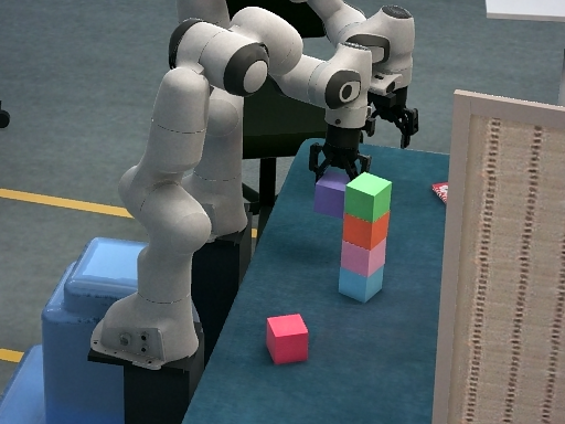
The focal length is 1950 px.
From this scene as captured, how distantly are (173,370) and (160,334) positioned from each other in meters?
0.09

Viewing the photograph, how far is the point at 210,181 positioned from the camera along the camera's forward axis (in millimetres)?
4397

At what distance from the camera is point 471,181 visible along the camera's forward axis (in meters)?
3.16

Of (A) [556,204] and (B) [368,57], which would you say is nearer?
(A) [556,204]

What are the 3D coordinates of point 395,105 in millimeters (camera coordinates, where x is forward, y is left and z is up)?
(4482, -259, 244)

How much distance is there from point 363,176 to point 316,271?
29.1 centimetres

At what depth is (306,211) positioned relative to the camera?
4575 millimetres

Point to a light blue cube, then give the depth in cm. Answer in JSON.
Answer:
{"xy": [356, 288], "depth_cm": 425.5}

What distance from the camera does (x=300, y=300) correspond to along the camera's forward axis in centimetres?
425.8

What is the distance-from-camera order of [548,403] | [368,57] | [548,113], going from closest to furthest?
[548,113] < [548,403] < [368,57]

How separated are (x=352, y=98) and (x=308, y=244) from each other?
0.44 metres

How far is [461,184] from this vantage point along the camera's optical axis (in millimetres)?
3161

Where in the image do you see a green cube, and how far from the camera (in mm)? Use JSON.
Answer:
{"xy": [365, 198], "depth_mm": 4132}

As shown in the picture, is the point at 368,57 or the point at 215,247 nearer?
the point at 368,57

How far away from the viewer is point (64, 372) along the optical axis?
171.07 inches

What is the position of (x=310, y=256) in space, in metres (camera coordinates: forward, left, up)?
(4.410, -0.063, -0.101)

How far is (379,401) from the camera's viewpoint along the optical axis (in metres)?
3.96

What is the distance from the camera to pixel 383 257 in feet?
13.97

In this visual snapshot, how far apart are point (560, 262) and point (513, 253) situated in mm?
77

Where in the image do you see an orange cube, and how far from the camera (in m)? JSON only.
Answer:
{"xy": [363, 235], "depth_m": 4.181}
